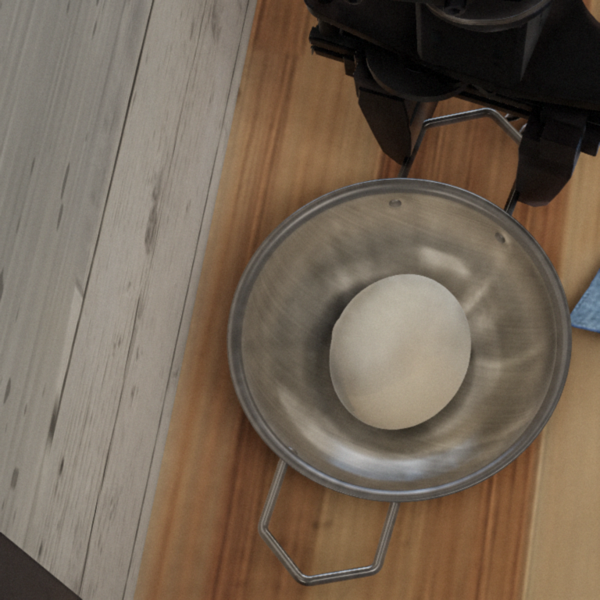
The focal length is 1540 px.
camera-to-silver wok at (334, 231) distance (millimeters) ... 468
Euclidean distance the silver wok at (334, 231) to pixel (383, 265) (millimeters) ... 20
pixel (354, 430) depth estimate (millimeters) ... 461
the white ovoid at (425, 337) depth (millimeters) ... 433
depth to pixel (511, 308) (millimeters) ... 464
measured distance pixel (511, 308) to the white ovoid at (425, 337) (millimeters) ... 42
